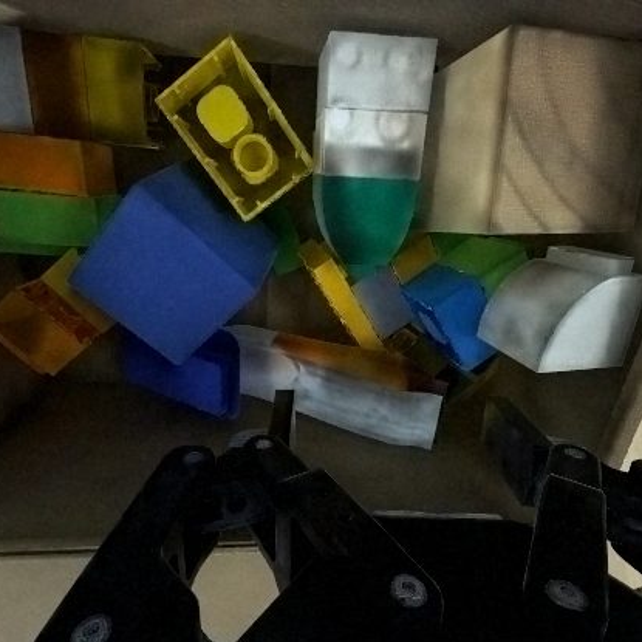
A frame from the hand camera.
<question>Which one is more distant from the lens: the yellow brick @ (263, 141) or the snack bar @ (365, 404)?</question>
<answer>the snack bar</answer>
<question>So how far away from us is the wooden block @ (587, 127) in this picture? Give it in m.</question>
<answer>0.112 metres</answer>
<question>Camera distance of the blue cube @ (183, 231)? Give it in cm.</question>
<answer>13.1 centimetres</answer>
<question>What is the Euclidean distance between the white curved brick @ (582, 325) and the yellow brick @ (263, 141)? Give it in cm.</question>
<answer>11.5 centimetres</answer>
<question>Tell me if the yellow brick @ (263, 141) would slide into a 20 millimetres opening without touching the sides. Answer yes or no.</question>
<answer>no</answer>
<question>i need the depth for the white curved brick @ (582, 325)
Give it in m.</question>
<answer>0.119 metres</answer>
